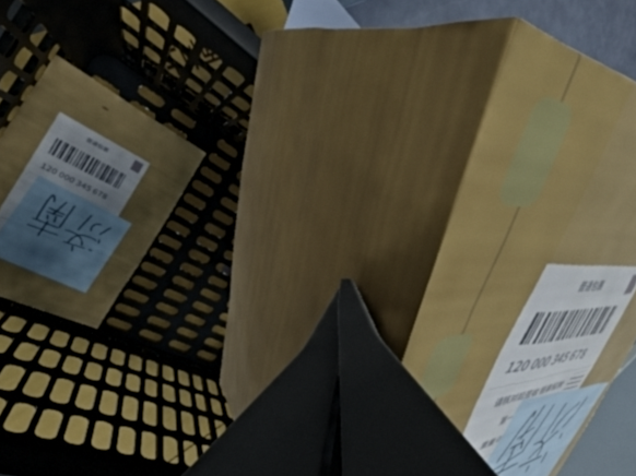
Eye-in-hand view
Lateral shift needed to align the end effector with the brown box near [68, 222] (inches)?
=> Just about 9.9 in left.
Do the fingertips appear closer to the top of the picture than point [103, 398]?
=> Yes.
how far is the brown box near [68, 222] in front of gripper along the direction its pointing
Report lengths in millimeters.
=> 210 mm along the approach axis.
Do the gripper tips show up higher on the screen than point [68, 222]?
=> No.
